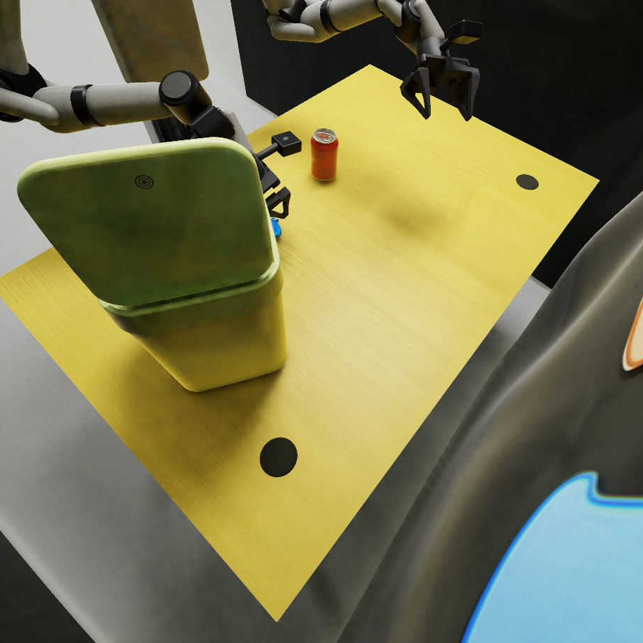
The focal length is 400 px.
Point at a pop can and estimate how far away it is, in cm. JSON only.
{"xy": [319, 144], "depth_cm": 91.7}
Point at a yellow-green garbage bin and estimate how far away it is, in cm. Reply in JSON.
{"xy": [213, 235], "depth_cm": 41.6}
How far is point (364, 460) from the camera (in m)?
0.650
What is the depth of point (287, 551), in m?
0.575
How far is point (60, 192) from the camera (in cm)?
33.1
